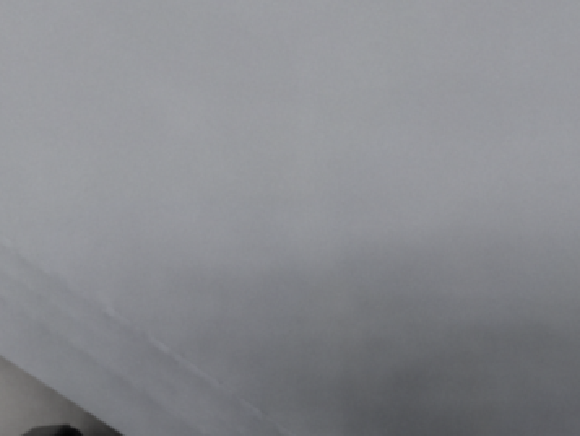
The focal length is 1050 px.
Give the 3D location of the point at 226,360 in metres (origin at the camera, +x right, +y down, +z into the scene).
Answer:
(-0.007, 0.016, 0.118)

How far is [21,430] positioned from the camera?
139mm

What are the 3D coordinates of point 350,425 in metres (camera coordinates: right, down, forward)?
(0.007, 0.023, 0.116)

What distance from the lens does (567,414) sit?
11.3 cm

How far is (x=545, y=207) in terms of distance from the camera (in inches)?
4.34

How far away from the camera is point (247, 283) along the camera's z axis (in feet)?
0.380

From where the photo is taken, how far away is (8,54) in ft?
0.378

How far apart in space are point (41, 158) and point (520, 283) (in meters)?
0.054

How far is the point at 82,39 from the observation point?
0.373 feet

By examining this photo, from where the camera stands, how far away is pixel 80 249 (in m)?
0.119

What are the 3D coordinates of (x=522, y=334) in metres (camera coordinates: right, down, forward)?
(0.025, 0.013, 0.112)

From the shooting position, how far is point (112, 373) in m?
0.127

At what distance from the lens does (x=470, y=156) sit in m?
0.110

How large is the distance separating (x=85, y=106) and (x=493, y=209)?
45 millimetres

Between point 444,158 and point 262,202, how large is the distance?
0.020m
